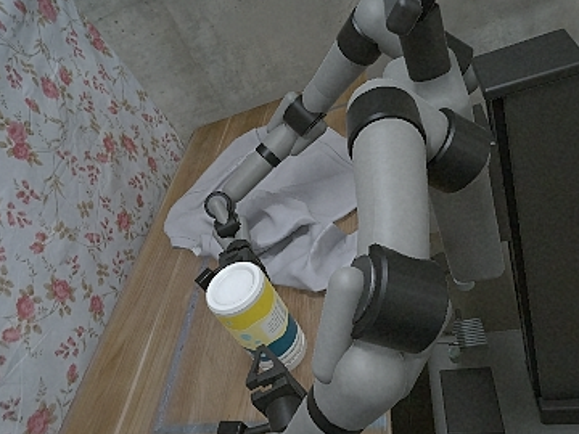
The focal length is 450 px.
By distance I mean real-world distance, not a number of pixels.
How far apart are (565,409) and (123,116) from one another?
1.544 m

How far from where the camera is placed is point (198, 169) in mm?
1596

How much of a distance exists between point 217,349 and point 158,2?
48.05 inches

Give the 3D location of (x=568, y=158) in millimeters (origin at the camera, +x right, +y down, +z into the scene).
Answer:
(417, -88, 705)

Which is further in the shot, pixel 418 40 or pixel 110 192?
pixel 110 192

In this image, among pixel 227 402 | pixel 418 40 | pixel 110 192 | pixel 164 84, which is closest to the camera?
pixel 418 40

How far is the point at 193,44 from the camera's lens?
5.363 ft

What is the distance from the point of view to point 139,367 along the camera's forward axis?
1.013 m

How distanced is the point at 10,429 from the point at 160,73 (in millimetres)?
1299

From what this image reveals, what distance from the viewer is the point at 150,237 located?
1.400 metres

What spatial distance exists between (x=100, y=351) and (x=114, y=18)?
3.835 ft

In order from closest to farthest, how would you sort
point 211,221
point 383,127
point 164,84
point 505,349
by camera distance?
point 383,127 → point 211,221 → point 505,349 → point 164,84

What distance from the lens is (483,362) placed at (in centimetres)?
142.0

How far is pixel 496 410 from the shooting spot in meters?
1.302

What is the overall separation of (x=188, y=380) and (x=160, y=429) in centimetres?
10.7

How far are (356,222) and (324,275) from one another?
19.0 cm

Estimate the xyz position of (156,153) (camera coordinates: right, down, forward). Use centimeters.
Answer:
(-49.1, -23.2, 163.6)

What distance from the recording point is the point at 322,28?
1557 mm

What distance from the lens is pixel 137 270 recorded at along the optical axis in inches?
50.95

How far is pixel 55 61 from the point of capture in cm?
127.1

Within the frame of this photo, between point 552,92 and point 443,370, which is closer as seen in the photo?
point 552,92

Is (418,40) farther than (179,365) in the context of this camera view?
No

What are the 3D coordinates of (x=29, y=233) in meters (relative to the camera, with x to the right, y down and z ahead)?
(-0.609, 0.040, 1.024)
